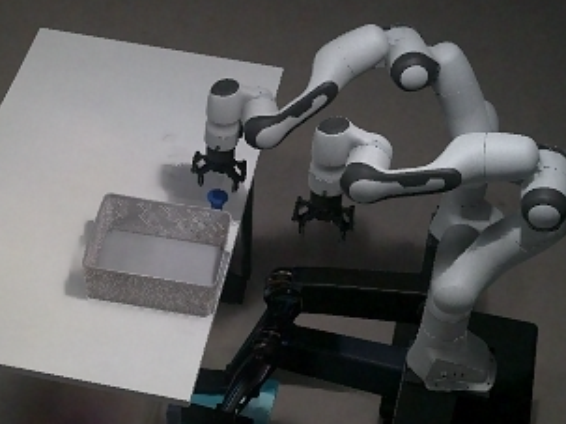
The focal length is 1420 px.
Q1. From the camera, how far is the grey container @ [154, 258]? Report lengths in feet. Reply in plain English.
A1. 12.1ft or so.

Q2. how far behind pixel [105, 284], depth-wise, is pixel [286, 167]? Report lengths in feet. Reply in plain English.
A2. Close to 5.4ft.

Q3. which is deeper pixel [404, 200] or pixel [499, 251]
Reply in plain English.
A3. My answer is pixel [404, 200].

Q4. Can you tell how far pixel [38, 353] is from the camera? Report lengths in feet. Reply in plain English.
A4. Estimated at 11.2ft.

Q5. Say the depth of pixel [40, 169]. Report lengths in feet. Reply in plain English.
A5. Maybe 12.8ft.

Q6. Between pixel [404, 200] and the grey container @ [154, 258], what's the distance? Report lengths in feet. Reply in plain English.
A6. Roughly 5.3ft in a straight line.

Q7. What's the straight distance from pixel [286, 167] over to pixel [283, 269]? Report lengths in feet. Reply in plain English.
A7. approx 3.9ft

